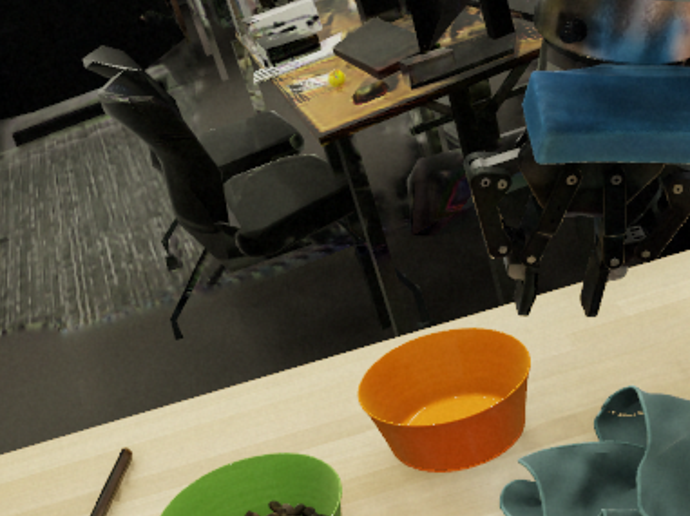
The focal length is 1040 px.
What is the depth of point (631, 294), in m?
0.824
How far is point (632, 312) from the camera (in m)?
0.800
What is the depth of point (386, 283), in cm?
247.7
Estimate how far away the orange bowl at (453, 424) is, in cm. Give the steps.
Real size ≈ 11.4 cm
Edges: (358, 400), (527, 400)
Apparent size = 527 - 358 = 169 px
Distance from the camera = focal length * real size / apparent size = 1040 * 11.4 / 169 = 70.2 cm
